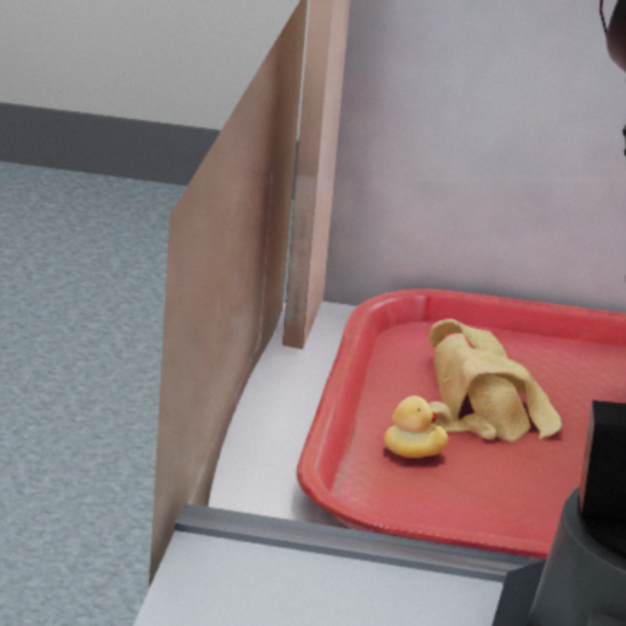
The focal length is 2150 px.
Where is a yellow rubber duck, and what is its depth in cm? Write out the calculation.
Location: (409, 439)
Opposite edges: (394, 412), (436, 454)
Apparent span = √((436 − 394)² + (454 − 412)²) = 59 px
Physical span ≈ 3.2 cm
Depth = focal length × physical span / apparent span = 2150 × 3.2 / 59 = 116.6 cm
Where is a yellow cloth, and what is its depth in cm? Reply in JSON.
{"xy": [461, 365], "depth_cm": 119.4}
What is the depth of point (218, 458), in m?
1.202
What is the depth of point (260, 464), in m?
1.157
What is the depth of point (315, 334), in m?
1.310
